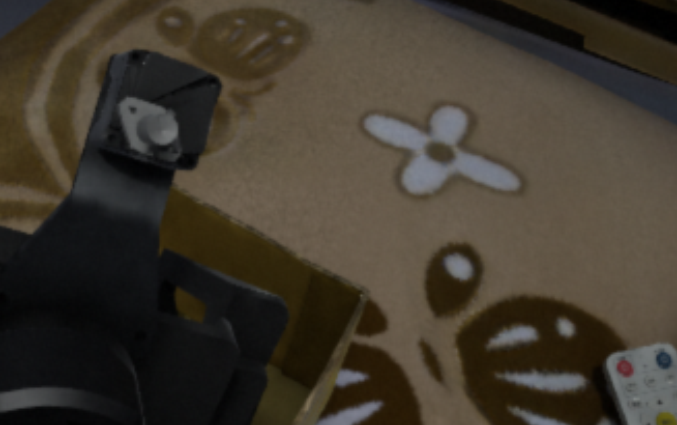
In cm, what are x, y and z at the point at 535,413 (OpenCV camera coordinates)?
(11.3, 11.6, 73.3)

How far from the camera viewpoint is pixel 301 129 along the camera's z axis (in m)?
0.842

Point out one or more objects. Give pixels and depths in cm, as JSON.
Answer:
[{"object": "white tv remote", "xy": [671, 419], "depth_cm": 70.6}]

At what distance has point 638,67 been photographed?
1628 millimetres

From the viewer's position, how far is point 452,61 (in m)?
0.918

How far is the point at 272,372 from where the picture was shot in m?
0.702

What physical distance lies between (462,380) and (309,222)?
0.141 m

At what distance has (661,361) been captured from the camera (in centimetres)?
71.8

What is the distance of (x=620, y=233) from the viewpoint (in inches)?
32.65

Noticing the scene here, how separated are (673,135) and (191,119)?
68.2 cm

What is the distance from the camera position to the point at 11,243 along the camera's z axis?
0.329 metres

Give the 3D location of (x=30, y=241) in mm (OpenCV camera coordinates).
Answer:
(-80, 8, 304)

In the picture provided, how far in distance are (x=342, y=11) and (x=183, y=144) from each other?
0.664m

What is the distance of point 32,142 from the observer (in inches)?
31.86

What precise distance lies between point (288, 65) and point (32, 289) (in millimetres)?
601
